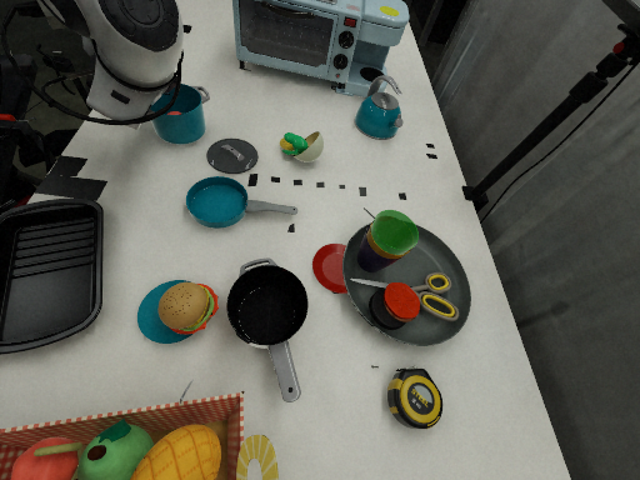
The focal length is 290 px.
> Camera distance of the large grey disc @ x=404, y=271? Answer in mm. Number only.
569
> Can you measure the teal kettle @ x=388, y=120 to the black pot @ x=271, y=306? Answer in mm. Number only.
553
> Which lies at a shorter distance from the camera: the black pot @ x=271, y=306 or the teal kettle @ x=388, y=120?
black pot
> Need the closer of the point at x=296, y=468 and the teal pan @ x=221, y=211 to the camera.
point at x=296, y=468
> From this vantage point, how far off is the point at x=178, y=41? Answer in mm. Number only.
314
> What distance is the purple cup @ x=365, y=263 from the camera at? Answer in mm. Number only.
522
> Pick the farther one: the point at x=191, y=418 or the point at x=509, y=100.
point at x=509, y=100
